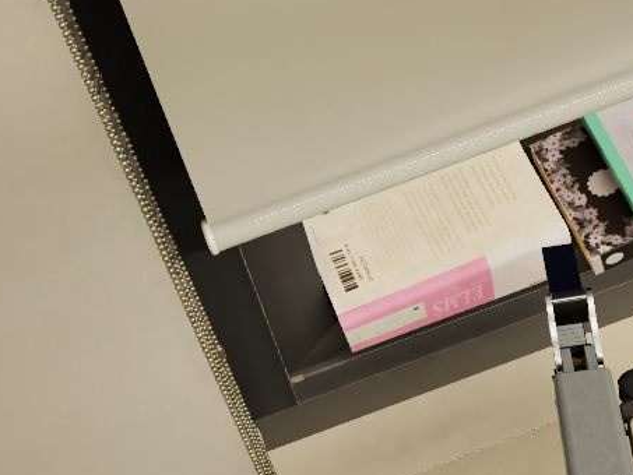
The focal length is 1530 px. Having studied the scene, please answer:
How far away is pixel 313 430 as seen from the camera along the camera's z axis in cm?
136.3

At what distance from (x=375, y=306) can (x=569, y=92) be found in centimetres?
34.2

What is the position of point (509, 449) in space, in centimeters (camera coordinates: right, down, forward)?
(16.7, 18.3, 134.6)

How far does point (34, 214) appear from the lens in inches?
34.74

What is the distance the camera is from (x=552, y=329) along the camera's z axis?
1088 millimetres

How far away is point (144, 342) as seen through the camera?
1.01m

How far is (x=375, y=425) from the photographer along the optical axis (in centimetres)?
136.2

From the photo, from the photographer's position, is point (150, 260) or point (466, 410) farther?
point (466, 410)

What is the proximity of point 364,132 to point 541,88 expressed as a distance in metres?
0.12

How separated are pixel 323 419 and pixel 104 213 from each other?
0.50 metres

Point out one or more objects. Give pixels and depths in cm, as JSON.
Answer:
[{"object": "black book", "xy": [583, 189], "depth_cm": 130.1}]

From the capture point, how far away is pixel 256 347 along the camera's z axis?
123.9 centimetres

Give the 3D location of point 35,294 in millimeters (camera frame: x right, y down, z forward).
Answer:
(-171, 34, 937)

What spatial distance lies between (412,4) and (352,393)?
1.817 feet

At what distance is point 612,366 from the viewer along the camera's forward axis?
1.35 metres

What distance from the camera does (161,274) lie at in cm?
96.0
